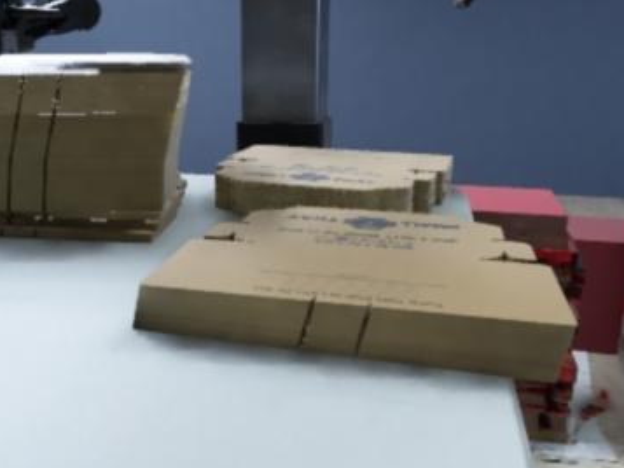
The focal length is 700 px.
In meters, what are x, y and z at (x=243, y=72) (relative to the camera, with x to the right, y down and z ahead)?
(-0.123, -0.286, 1.220)

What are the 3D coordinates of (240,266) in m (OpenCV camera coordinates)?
(-0.049, 0.022, 0.468)

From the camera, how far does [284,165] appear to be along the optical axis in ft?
2.594

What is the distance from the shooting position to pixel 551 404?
65.76 inches

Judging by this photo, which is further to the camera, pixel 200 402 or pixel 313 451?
pixel 200 402

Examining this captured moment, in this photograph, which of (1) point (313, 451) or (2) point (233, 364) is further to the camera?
(2) point (233, 364)

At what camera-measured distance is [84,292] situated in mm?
504

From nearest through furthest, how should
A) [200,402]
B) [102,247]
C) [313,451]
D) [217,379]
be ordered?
[313,451], [200,402], [217,379], [102,247]

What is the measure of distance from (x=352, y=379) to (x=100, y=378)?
0.139m

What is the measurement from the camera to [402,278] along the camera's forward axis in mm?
455

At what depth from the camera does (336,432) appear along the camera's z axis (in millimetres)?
341

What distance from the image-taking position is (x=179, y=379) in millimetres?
384

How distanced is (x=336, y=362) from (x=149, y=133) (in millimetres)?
313

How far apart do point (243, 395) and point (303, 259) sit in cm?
13.7

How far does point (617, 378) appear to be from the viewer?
79.78 inches

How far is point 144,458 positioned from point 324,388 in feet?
0.354

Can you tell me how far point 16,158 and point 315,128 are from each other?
670mm

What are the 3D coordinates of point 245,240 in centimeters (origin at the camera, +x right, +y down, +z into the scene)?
(-5.1, 0.5, 52.6)

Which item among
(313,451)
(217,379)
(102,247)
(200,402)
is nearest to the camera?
(313,451)

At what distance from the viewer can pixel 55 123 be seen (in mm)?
614

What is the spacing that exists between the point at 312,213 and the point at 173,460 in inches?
12.65

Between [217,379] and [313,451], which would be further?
[217,379]

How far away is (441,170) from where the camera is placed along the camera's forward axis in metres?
0.774
